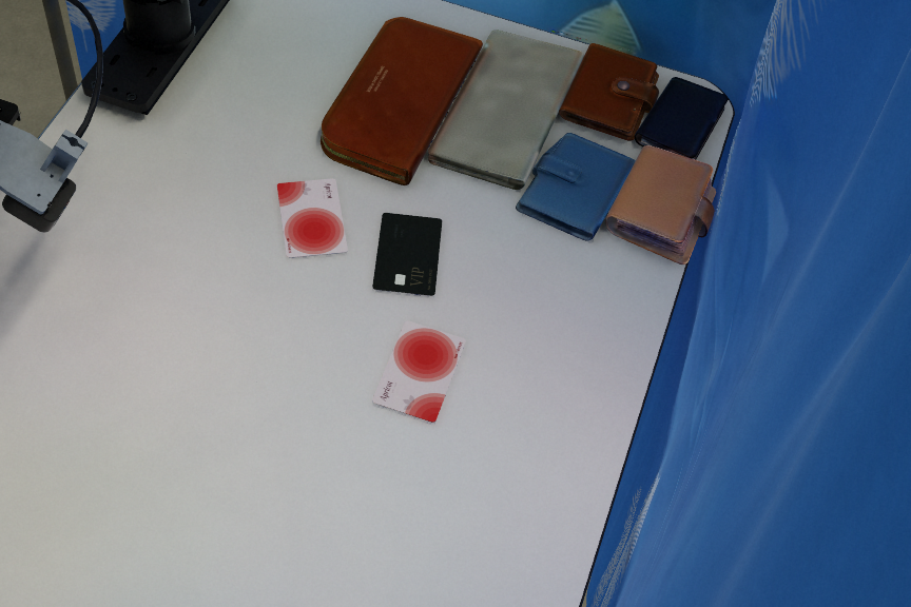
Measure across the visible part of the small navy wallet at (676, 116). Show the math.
True size ~ 6.1 cm
Endpoints: (654, 104), (709, 135)
Size in the image = sqrt((709 - 654)**2 + (135 - 104)**2) = 63 px
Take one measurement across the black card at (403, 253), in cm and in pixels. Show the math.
True size ~ 5.4 cm
Endpoints: (377, 250), (438, 257)
Size in the image = sqrt((438 - 377)**2 + (257 - 250)**2) = 61 px
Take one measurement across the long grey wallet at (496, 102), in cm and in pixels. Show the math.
True size ~ 9.8 cm
Endpoints: (461, 87), (551, 128)
Size in the image = sqrt((551 - 461)**2 + (128 - 87)**2) = 99 px
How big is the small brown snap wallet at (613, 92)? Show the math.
True size ~ 8.1 cm
Endpoints: (573, 79), (653, 106)
Size in the image = sqrt((653 - 573)**2 + (106 - 79)**2) = 84 px
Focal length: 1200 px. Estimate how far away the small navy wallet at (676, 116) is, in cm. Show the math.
Distance from the camera = focal length * true size / size in the image = 1200 * 6.1 / 63 = 116.2 cm
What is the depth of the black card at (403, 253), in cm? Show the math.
Distance from the camera = focal length * true size / size in the image = 1200 * 5.4 / 61 = 106.2 cm
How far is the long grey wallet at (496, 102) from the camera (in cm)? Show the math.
Distance from the camera = focal length * true size / size in the image = 1200 * 9.8 / 99 = 118.8 cm
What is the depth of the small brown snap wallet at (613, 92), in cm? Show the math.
Distance from the camera = focal length * true size / size in the image = 1200 * 8.1 / 84 = 115.7 cm
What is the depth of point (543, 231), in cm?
108.2
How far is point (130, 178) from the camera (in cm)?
110.0
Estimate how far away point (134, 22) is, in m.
1.14
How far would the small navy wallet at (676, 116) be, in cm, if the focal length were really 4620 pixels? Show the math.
Distance from the camera = focal length * true size / size in the image = 4620 * 6.1 / 63 = 447.3 cm
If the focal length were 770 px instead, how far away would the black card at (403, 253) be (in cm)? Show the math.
Distance from the camera = focal length * true size / size in the image = 770 * 5.4 / 61 = 68.2 cm
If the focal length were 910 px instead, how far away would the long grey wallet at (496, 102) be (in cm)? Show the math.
Distance from the camera = focal length * true size / size in the image = 910 * 9.8 / 99 = 90.1 cm
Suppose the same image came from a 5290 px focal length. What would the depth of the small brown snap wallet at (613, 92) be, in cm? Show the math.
Distance from the camera = focal length * true size / size in the image = 5290 * 8.1 / 84 = 510.1 cm
